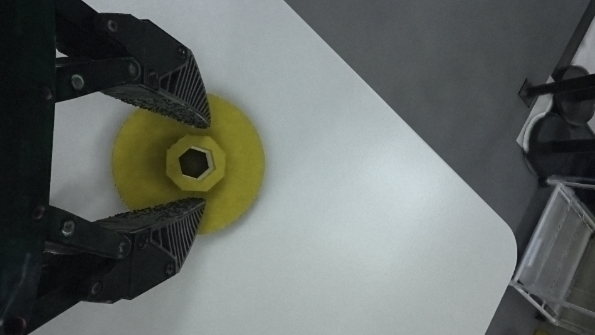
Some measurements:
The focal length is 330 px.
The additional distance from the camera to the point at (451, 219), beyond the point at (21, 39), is 233 mm.
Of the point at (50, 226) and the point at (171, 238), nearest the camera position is the point at (50, 226).
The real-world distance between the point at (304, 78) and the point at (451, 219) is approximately 184 mm.
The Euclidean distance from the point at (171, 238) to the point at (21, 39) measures 99 mm.
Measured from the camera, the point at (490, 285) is 315 mm away.
